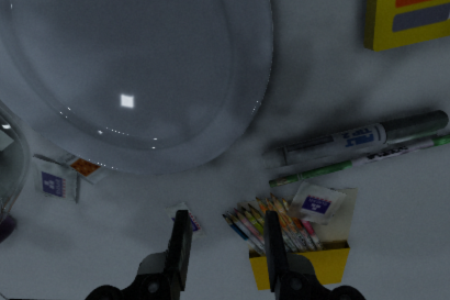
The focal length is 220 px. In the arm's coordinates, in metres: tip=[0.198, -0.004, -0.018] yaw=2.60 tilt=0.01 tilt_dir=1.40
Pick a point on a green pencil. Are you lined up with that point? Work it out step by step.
Green pencil: pixel (404, 150)
Going straight down, the gripper lands at: (229, 152)
Error right in the picture ≈ 0.147 m
Error up in the picture ≈ 0.006 m
Picture right, in the arm's axes = (cos(yaw), sin(yaw)) = (cos(2.60), sin(2.60)) = (-0.857, 0.516)
Picture up, in the arm's axes = (-sin(yaw), cos(yaw)) = (-0.516, -0.857)
Move = error right * picture right + error up * picture up = 0.147 * (-0.857, 0.516) + 0.006 * (-0.516, -0.857) = (-0.129, 0.071) m
Target = tip + move = (0.198, -0.004) + (-0.129, 0.071) = (0.069, 0.067) m
Length of the move = sqrt((-0.129)^2 + 0.071^2) = 0.147 m
Lined up (within 0.02 m)? 0.147 >= 0.02, so no
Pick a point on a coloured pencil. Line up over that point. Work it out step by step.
Coloured pencil: pixel (279, 208)
Going straight down, the gripper lands at: (229, 152)
Error right in the picture ≈ 0.051 m
Error up in the picture ≈ -0.063 m
Picture right, in the arm's axes = (cos(yaw), sin(yaw)) = (cos(2.60), sin(2.60)) = (-0.857, 0.516)
Picture up, in the arm's axes = (-sin(yaw), cos(yaw)) = (-0.516, -0.857)
Move = error right * picture right + error up * picture up = 0.051 * (-0.857, 0.516) + (-0.063) * (-0.516, -0.857) = (-0.011, 0.080) m
Target = tip + move = (0.198, -0.004) + (-0.011, 0.080) = (0.187, 0.076) m
Length of the move = sqrt((-0.011)^2 + 0.080^2) = 0.081 m
Lined up before the move (within 0.02 m)? 0.081 >= 0.02, so no
